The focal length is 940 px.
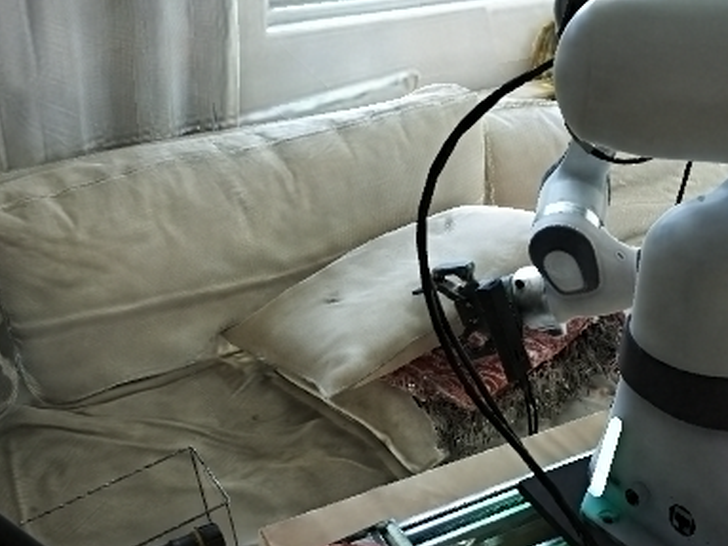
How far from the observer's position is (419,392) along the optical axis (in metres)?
1.360

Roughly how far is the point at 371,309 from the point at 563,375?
33.9cm

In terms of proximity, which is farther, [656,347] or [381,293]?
[381,293]

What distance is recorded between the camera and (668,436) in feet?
2.128

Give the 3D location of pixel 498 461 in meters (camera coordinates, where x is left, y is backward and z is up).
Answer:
(-0.120, -0.829, -0.167)

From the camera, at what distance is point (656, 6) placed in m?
0.553

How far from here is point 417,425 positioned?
4.378 ft

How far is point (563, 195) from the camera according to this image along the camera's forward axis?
1.216 meters

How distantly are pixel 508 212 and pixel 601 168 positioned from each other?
36.0cm

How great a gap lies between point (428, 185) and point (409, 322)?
2.396ft

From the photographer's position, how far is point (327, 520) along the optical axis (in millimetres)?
767

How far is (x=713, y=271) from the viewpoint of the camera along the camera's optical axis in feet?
1.949

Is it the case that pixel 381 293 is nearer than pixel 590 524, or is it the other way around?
pixel 590 524

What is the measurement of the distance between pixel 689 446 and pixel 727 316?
9.8 cm

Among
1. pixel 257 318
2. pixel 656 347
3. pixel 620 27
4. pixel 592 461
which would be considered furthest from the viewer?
pixel 257 318

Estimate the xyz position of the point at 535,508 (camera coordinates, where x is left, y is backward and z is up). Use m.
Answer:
(-0.133, -0.724, -0.183)

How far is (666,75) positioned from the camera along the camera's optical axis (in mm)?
543
